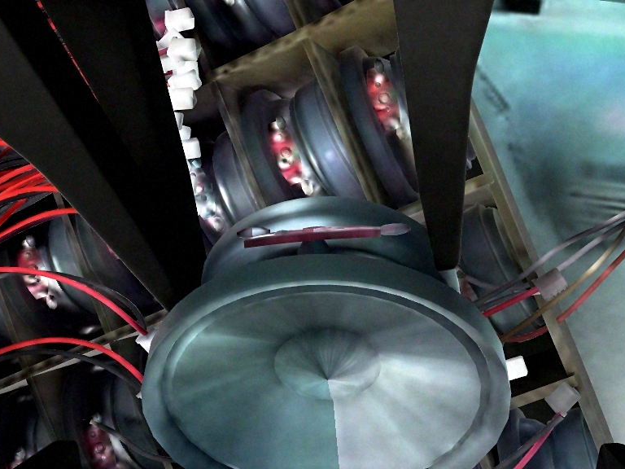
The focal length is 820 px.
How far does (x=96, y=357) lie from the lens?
288 millimetres

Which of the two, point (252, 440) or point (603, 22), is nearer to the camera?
point (252, 440)

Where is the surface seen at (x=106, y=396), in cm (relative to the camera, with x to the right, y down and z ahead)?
(-6.8, 5.3, 27.4)

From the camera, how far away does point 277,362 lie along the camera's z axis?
129mm

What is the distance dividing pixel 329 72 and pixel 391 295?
146mm

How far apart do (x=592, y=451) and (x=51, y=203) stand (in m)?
0.200

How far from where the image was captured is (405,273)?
0.355 ft

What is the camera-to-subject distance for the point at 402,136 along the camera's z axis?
9.21 inches

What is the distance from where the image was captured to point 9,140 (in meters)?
0.101

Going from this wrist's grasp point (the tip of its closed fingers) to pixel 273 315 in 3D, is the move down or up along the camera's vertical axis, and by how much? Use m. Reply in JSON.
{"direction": "up", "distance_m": 0.022}

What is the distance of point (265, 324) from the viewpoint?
4.68 inches

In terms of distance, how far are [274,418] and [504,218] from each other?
0.370 ft

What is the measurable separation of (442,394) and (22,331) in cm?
18.4

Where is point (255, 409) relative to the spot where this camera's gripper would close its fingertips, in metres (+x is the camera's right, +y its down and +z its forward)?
(-0.013, -0.006, 0.018)

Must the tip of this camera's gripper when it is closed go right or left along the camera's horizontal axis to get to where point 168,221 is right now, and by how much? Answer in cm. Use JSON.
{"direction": "left", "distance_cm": 2.5}

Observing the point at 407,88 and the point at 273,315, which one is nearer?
the point at 407,88

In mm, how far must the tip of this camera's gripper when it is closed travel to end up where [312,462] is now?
24

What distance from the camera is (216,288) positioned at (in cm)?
11.0

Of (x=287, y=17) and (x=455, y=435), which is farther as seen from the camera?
(x=287, y=17)

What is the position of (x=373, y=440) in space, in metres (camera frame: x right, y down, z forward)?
(0.010, 0.034, 0.136)

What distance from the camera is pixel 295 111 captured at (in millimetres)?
249

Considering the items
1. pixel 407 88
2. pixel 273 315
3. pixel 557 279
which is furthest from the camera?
pixel 557 279

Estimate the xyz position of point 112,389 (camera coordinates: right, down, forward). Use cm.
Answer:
(-6.5, 5.1, 27.3)

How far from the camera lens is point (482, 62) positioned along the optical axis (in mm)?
279

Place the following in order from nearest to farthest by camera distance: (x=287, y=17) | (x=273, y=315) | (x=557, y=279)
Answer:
(x=273, y=315) < (x=557, y=279) < (x=287, y=17)

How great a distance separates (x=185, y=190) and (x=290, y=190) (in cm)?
11.3
